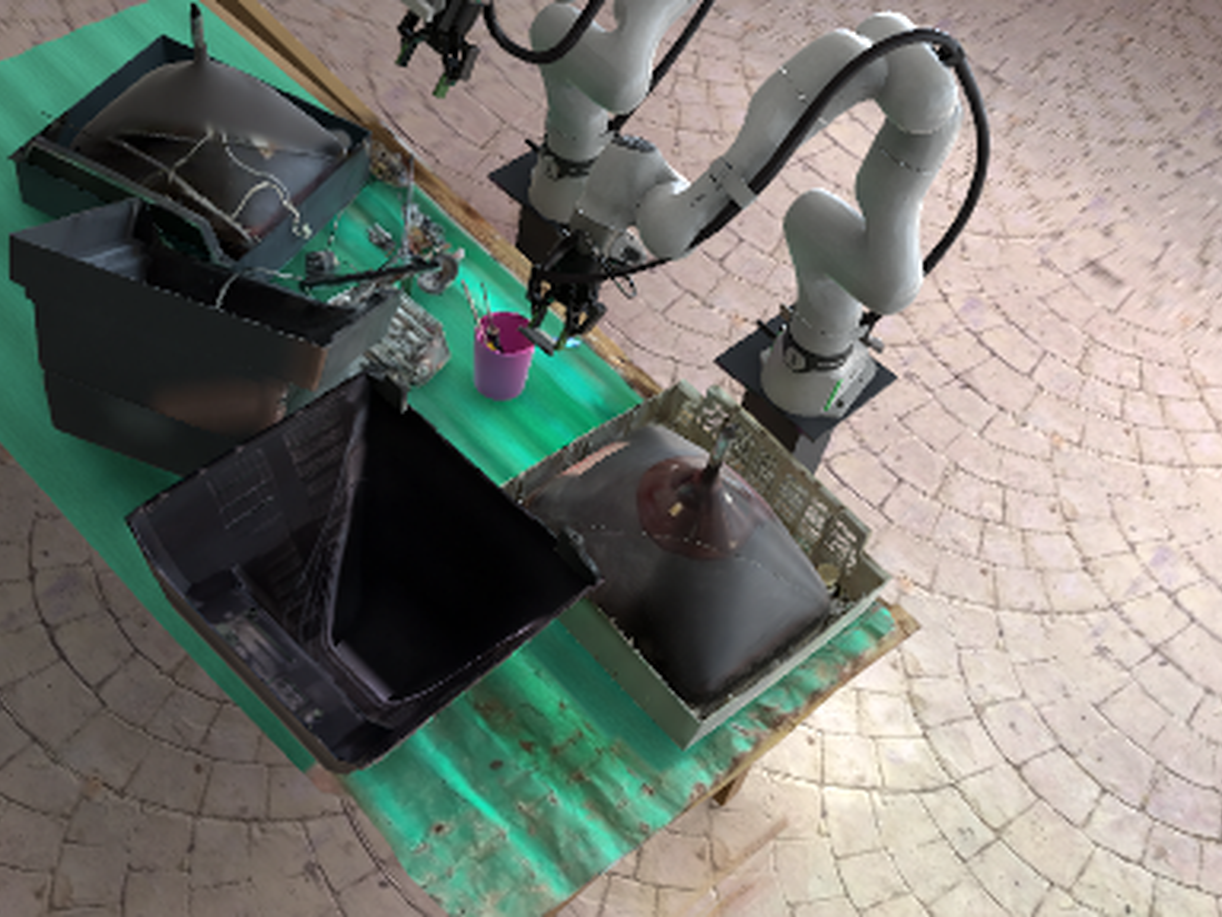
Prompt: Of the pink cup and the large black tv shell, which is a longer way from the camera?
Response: the pink cup

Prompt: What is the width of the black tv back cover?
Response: 1.5ft

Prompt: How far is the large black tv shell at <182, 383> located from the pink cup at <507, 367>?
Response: 1.9ft

